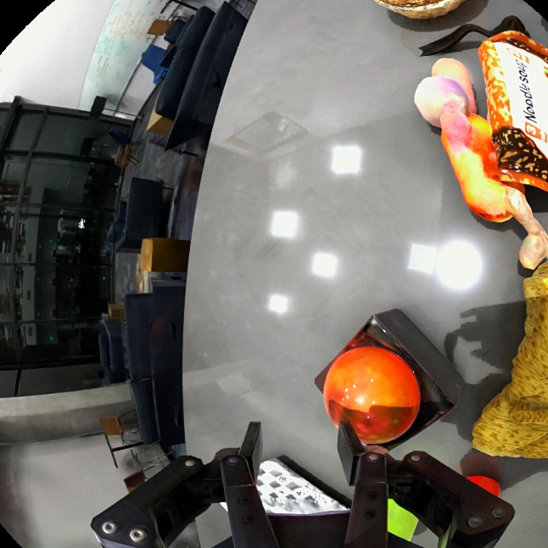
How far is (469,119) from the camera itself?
151 mm

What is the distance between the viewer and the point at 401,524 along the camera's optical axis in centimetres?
15.4

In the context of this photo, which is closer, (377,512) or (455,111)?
(377,512)

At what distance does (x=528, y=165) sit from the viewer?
111mm

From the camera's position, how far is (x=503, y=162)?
0.125 meters

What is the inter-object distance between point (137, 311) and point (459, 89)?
6.894 ft

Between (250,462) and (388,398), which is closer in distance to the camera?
(250,462)

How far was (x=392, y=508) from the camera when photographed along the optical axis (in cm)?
18.0

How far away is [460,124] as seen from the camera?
0.468 feet

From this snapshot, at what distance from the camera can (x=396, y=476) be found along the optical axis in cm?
7.4

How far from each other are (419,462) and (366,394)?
0.286 feet

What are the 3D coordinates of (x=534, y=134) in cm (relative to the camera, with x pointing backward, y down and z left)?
(-10.0, -11.2, -19.4)

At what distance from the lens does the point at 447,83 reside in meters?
0.155

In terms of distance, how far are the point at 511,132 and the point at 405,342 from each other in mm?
195

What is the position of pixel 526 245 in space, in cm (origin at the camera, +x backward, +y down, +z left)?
(-12.0, -2.5, -18.1)

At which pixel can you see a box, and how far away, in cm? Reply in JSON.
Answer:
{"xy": [382, 405], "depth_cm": 15.3}

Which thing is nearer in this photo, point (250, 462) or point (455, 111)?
point (250, 462)
